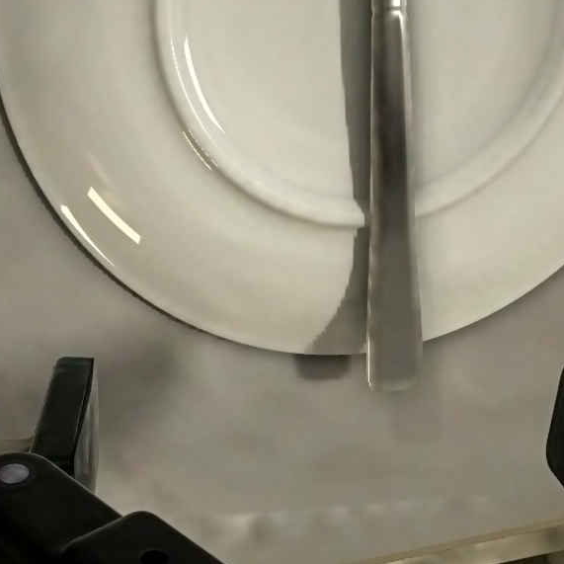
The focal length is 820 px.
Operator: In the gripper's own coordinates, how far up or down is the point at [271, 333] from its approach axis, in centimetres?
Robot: down by 2.3
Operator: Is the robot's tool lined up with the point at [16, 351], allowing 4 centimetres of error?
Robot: No.
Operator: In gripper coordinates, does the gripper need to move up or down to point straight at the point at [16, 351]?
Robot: down
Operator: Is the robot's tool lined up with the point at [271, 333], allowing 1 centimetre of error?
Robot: No.
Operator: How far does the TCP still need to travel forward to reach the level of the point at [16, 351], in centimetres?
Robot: 8.3
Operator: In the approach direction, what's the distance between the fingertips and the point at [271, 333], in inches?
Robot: 3.0
